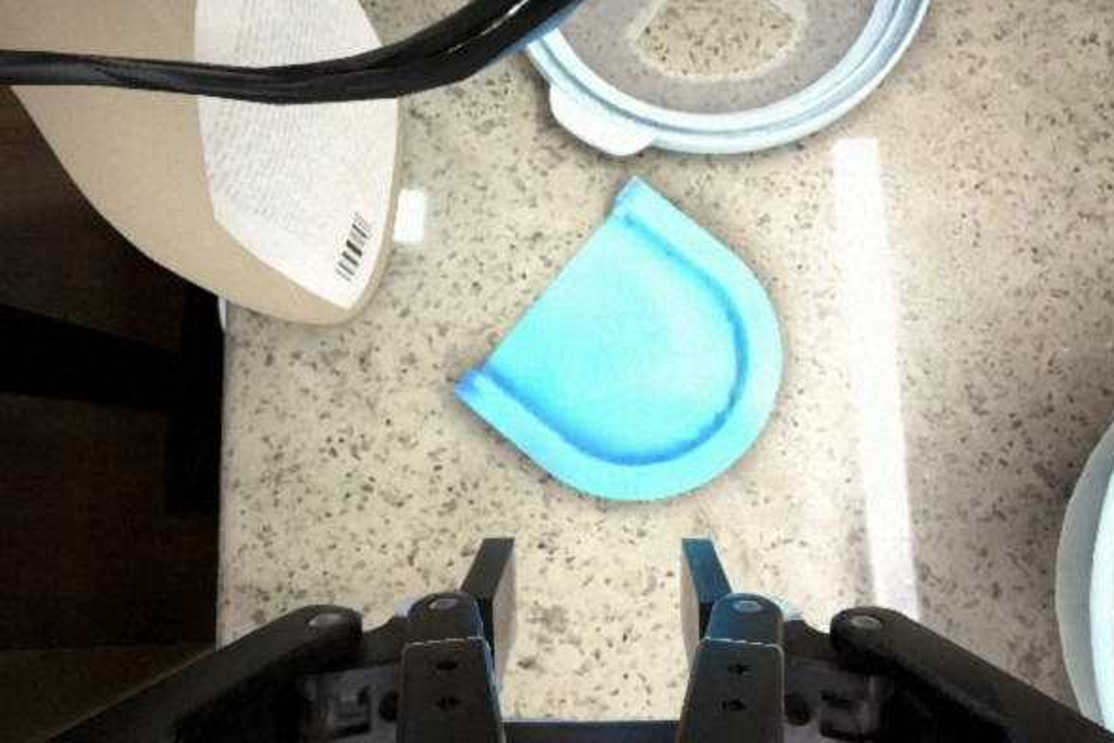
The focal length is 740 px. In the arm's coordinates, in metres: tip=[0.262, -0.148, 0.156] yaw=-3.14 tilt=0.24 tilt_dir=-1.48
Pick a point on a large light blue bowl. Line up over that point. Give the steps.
Large light blue bowl: at (1101, 480)
Spot straight below the gripper: (607, 535)
Error right in the picture ≈ 0.142 m
Error up in the picture ≈ 0.023 m
Picture right, in the arm's axes = (cos(yaw), sin(yaw)) = (cos(-3.14), sin(-3.14)) = (-1.000, -0.002)
Picture up, in the arm's axes = (-sin(yaw), cos(yaw)) = (0.002, -1.000)
Move = error right · picture right + error up · picture up = 0.142 · (-1.000, -0.002) + 0.023 · (0.002, -1.000) = (-0.142, -0.023) m
Goal = tip + move = (0.262, -0.148) + (-0.142, -0.023) = (0.120, -0.171) m
Length of the move = √((-0.142)² + (-0.023)²) = 0.144 m
Lined up already (within 0.02 m)? 0.144 ≥ 0.02, so no
